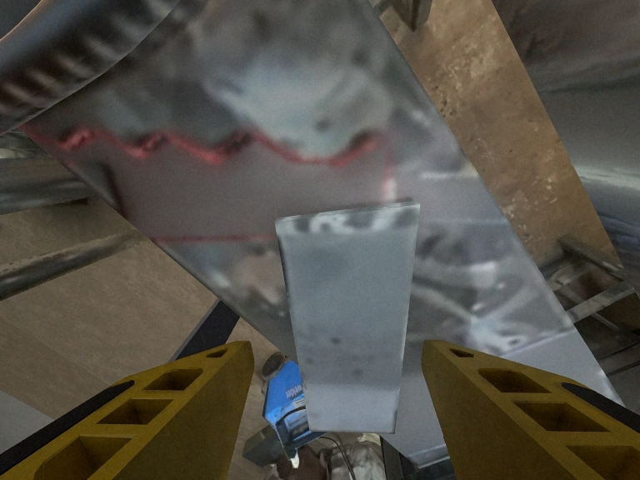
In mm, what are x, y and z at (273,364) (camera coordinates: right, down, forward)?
(-233, 628, 1152)

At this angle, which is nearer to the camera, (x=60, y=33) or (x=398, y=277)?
(x=60, y=33)

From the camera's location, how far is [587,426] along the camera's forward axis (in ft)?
0.148

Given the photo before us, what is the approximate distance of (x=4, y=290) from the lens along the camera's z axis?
0.122m

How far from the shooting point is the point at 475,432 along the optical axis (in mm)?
57

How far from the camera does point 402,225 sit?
0.222ft

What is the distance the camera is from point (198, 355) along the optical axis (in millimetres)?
75

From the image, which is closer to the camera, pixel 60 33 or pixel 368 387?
pixel 60 33

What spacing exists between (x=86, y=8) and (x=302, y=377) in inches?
4.62

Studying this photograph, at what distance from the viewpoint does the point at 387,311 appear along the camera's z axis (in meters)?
0.079

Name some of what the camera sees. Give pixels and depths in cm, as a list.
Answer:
- gray plate (372, 254): 7.2 cm
- blue machine (296, 431): 93.3 cm

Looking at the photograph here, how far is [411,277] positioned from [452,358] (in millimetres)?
26

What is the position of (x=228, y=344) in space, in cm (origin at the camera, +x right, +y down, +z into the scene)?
(-3.3, 3.8, 8.3)

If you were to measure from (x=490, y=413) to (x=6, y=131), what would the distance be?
139 millimetres

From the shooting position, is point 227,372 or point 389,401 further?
point 389,401

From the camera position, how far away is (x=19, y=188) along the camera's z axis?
0.092 meters

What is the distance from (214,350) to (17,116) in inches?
3.19

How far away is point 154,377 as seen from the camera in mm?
63
